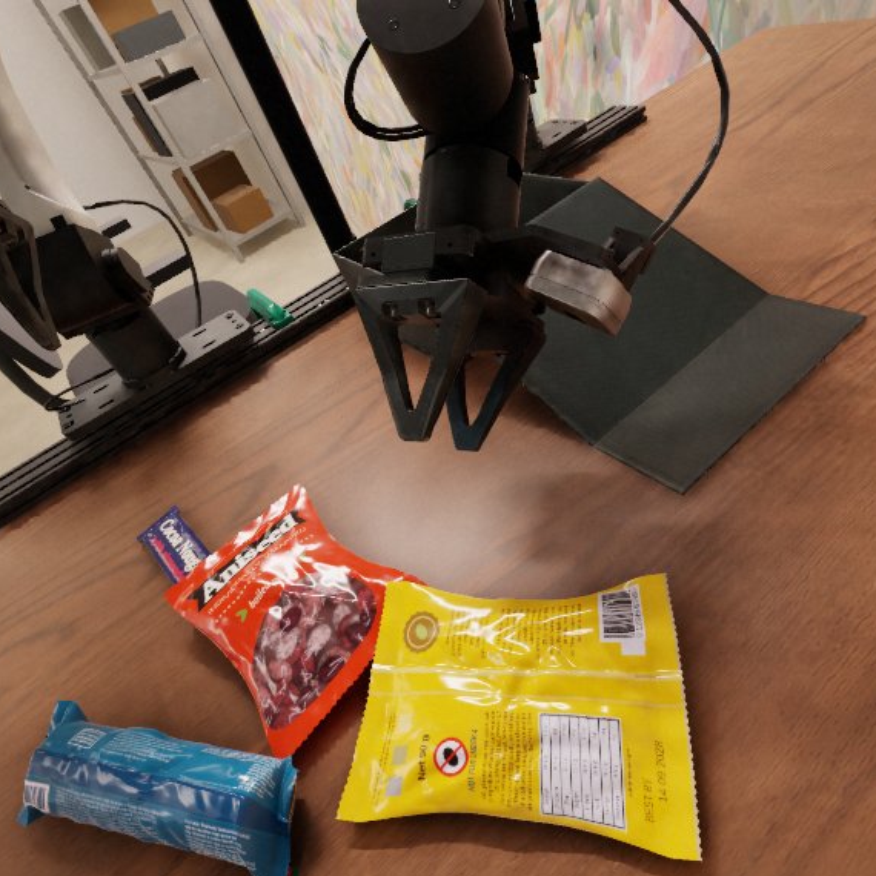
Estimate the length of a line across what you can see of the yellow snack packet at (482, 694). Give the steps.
True size ≈ 15.3 cm
Edges: (370, 681), (686, 718)
Apparent size = sqrt((686 - 370)^2 + (718 - 681)^2) = 318 px
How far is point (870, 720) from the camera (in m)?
0.244
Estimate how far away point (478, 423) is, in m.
0.346
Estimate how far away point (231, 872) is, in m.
0.276
